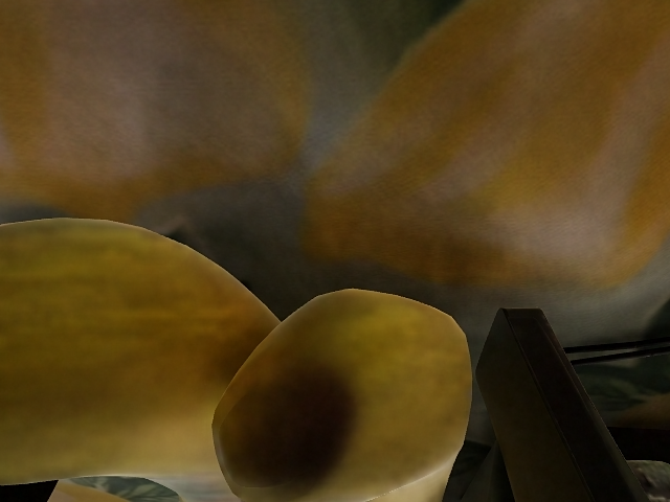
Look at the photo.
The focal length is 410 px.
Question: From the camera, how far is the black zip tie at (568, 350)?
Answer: 10.3 centimetres.

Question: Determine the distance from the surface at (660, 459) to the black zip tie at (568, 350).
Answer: 4.4 centimetres.

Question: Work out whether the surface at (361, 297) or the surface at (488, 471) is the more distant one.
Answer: The surface at (488, 471).

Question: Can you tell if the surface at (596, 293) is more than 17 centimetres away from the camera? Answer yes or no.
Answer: No.

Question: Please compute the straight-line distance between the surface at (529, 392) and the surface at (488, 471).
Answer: 7.9 centimetres.

